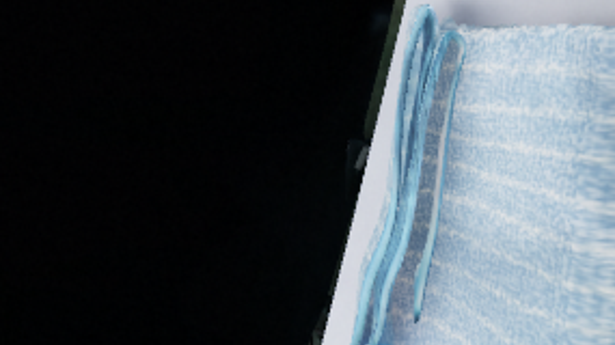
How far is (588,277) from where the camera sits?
204mm

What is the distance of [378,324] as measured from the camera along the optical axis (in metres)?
0.26

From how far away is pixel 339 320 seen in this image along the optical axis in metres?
0.35

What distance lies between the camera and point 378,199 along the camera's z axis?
323 mm

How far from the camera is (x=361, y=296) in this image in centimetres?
26.7

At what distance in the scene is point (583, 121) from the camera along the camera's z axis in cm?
20.4

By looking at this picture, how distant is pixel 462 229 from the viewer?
0.25 m

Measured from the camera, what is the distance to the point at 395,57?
0.31 metres
